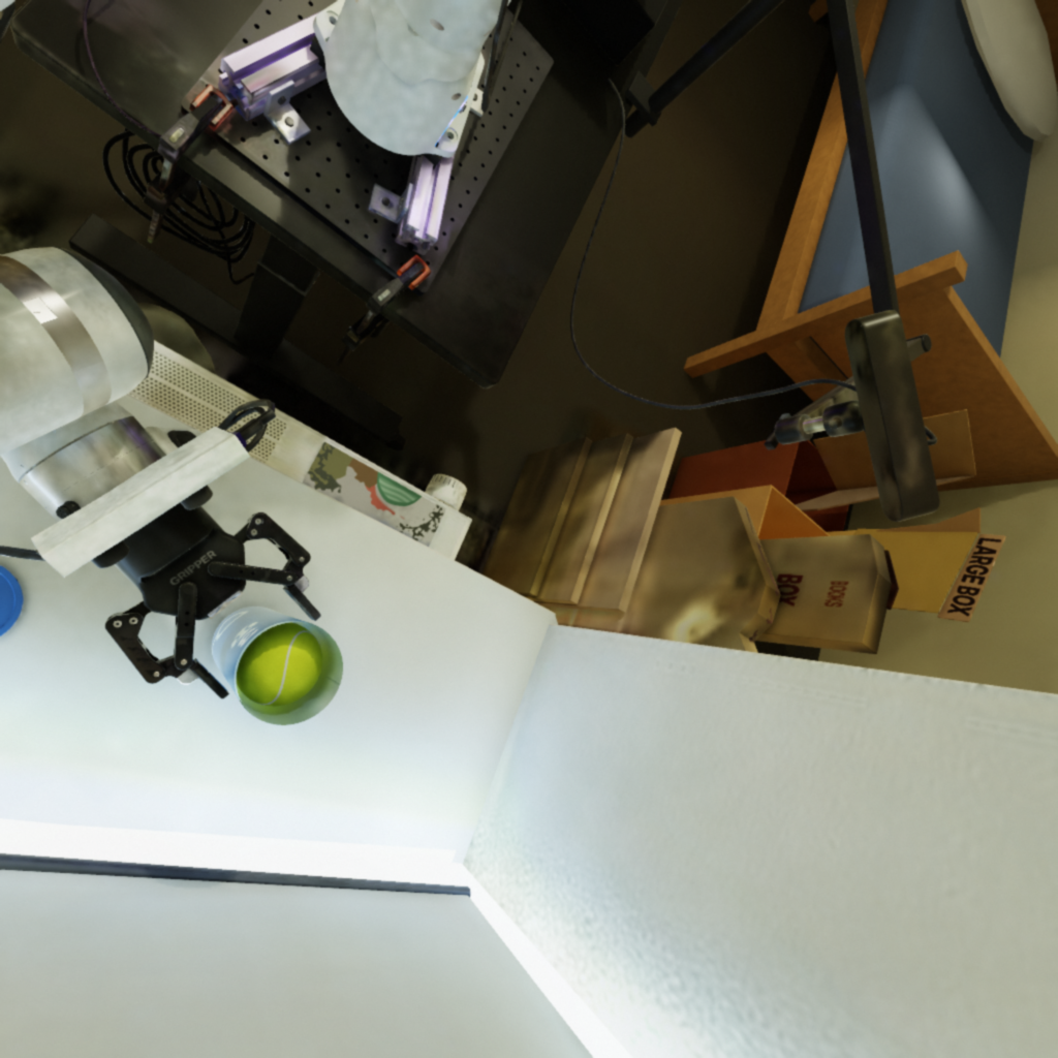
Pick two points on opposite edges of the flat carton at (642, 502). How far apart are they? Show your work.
Real size ≈ 42.4 cm
Edges: (578, 609), (678, 443)
Size in the image = sqrt((678 - 578)^2 + (609 - 443)^2) = 194 px
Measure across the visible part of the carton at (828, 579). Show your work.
Real size ≈ 18.3 cm
Edges: (826, 648), (830, 536)
Size in the image = sqrt((830 - 826)^2 + (648 - 536)^2) = 112 px
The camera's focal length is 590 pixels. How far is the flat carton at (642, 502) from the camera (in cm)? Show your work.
Distance from the camera = focal length * real size / size in the image = 590 * 42.4 / 194 = 128.9 cm
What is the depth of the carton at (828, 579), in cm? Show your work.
Distance from the camera = focal length * real size / size in the image = 590 * 18.3 / 112 = 96.4 cm
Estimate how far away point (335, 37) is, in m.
0.613
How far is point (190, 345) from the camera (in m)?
1.129
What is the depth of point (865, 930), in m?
0.370
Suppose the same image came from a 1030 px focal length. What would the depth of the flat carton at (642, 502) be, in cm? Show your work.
Distance from the camera = focal length * real size / size in the image = 1030 * 42.4 / 194 = 225.1 cm
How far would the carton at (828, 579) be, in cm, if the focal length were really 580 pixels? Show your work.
Distance from the camera = focal length * real size / size in the image = 580 * 18.3 / 112 = 94.8 cm
